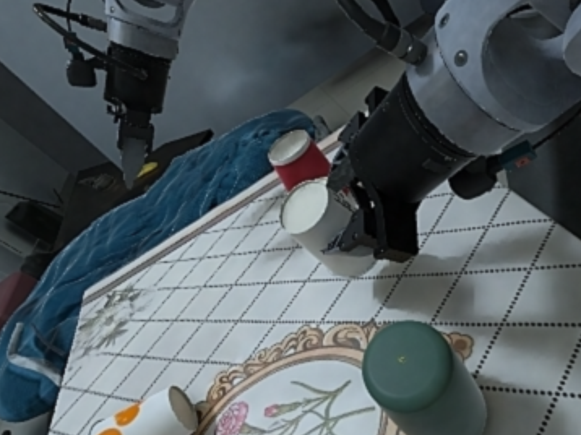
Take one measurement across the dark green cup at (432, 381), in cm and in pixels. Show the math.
Physical size ≈ 6.0 cm
Endpoints: (390, 418), (460, 358)
Size in pixels = √((460 - 390)² + (418 - 358)²) = 92 px
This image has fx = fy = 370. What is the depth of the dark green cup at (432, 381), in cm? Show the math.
Depth = focal length · physical size / size in pixels = 370 · 6.0 / 92 = 24.1 cm
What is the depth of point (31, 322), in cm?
151.6
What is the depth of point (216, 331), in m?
0.498
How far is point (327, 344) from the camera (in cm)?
40.6
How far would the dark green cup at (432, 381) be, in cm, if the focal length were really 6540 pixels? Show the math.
Depth = focal length · physical size / size in pixels = 6540 · 6.0 / 92 = 426.5 cm
